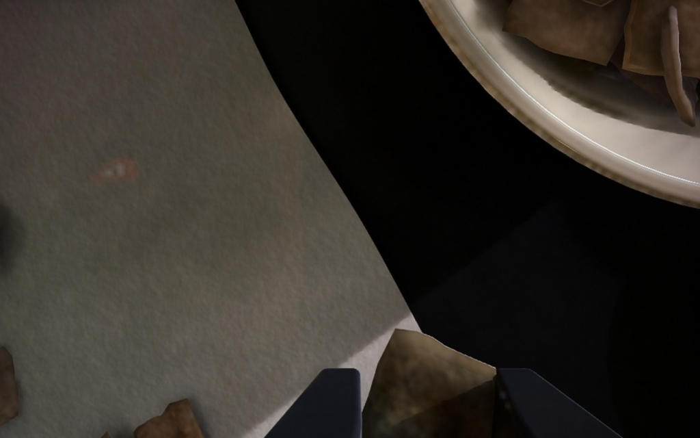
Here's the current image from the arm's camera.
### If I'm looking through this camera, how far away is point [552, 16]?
approx. 13.5 centimetres

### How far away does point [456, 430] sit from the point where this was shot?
approx. 9.1 centimetres

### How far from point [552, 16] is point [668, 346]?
approx. 8.0 centimetres

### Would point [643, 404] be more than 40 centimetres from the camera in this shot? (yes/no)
no

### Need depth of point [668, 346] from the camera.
approx. 17.6 centimetres

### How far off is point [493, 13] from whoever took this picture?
approx. 14.9 centimetres

